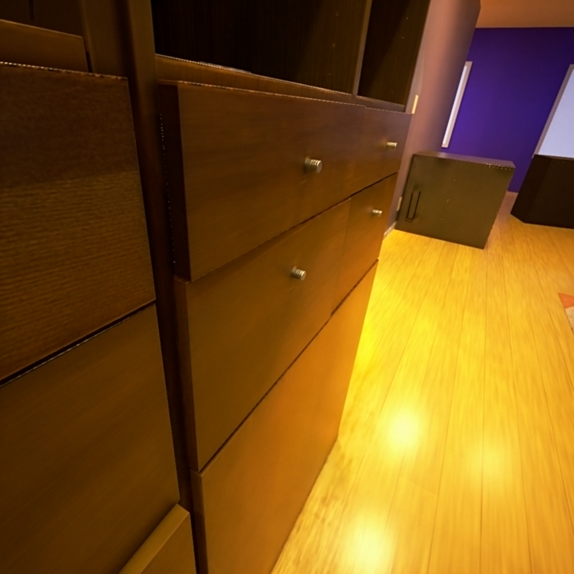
the drawer at (229, 194) vs the surface at (153, 555) farther:
the surface at (153, 555)
depth to the surface at (532, 499):
43 inches
Euclidean distance the surface at (176, 155) to the surface at (153, 555):
13 inches
depth at the surface at (336, 476):
44 inches
which farther the surface at (159, 383) vs the surface at (210, 491):
the surface at (210, 491)
